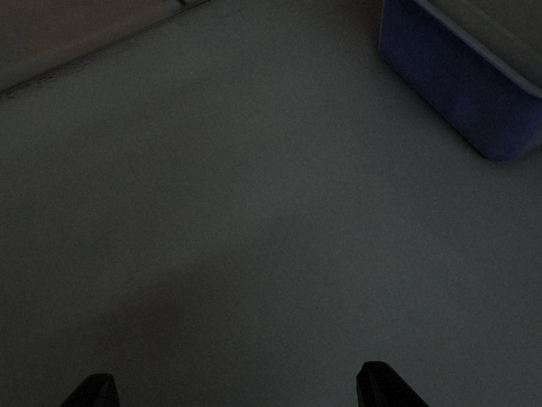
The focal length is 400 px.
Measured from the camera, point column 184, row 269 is 24 centimeters away.
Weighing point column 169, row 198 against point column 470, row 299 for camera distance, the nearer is point column 470, row 299.
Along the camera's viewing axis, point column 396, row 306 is 22 centimeters out.
